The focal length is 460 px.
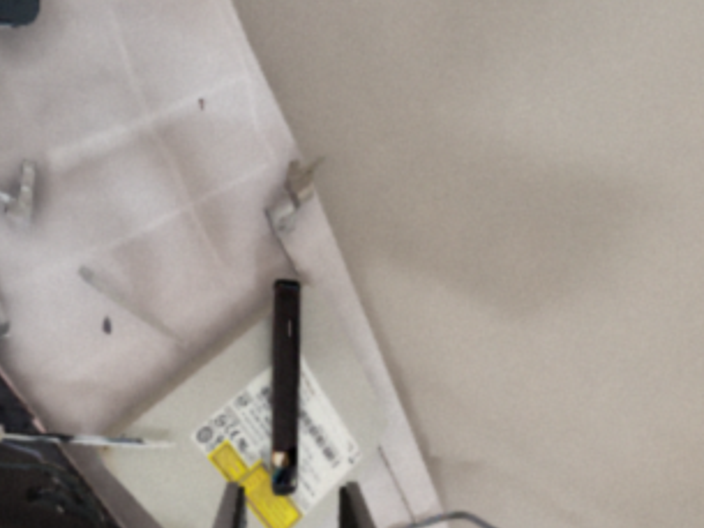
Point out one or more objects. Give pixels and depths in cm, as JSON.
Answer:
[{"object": "metal hinge bracket", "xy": [15, 215], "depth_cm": 15.0}]

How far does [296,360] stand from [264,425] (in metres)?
0.038

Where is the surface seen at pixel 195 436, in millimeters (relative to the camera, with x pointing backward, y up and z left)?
(-194, -81, 76)

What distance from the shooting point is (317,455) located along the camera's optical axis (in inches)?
9.35

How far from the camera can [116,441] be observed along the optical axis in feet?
0.546

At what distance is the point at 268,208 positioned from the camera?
0.730 ft

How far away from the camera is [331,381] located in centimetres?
24.0

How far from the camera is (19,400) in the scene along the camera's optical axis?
15.2 centimetres

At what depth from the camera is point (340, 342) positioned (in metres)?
0.243

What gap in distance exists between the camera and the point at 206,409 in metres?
0.197

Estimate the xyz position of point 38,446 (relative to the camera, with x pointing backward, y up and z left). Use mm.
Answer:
(-157, -73, 128)

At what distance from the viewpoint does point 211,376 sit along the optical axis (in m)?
0.197
